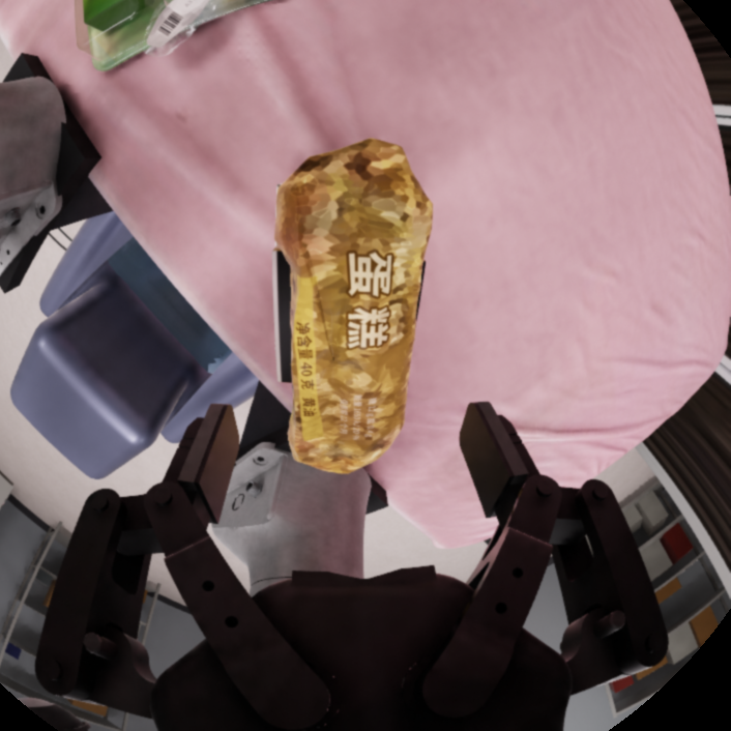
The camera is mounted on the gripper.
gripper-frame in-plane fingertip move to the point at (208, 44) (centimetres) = left: 11; up: 20
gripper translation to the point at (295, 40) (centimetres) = left: 4; up: 20; forward: 17
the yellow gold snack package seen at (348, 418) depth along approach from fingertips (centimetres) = 5
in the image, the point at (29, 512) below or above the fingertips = below
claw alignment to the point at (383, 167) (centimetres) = right: 1; up: 9
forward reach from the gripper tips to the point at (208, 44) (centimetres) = 17
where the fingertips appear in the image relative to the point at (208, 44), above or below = below
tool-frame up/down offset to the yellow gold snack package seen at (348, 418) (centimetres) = down: 4
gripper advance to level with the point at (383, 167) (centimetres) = 5
